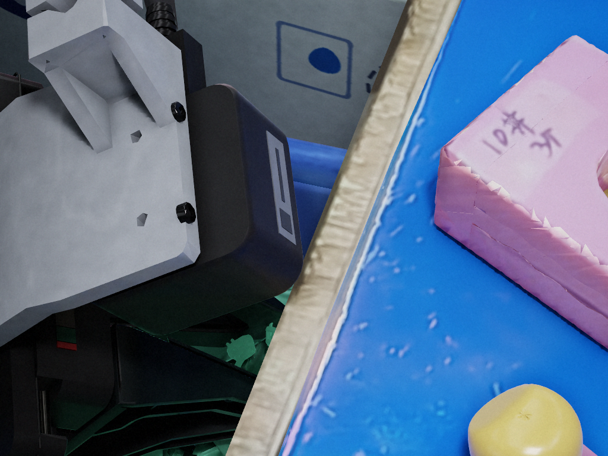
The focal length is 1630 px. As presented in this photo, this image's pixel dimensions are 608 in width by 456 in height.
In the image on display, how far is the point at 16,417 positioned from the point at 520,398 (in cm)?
11.3

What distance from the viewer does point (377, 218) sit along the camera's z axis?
357 millimetres

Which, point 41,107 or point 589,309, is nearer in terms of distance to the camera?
point 589,309

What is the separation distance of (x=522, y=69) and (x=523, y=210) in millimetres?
66

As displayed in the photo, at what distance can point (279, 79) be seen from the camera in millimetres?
673

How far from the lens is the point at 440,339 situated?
1.110 feet

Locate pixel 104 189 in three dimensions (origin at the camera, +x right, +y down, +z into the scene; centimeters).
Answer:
(-4.1, -0.8, 33.9)

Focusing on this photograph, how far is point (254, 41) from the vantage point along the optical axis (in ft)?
2.167

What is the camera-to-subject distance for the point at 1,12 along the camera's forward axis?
707 millimetres

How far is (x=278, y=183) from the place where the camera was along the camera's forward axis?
1.127 ft

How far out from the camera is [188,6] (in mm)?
658

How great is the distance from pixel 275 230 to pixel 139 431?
0.113m

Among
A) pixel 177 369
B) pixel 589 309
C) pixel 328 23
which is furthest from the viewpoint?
pixel 328 23

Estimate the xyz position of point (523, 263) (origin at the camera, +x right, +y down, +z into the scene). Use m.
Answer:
(0.045, 0.007, 0.337)

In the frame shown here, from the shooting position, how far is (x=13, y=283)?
34.4 cm

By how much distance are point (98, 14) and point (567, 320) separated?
4.54 inches

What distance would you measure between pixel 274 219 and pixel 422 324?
3.8 centimetres

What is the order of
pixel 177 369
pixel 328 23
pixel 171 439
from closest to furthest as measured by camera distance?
pixel 177 369 → pixel 171 439 → pixel 328 23

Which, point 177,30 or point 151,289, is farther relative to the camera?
point 177,30

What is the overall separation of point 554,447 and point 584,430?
28 millimetres

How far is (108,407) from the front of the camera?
0.373m

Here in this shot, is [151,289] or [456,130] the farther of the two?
[456,130]

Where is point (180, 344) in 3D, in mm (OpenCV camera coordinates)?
(-30, 28, 398)
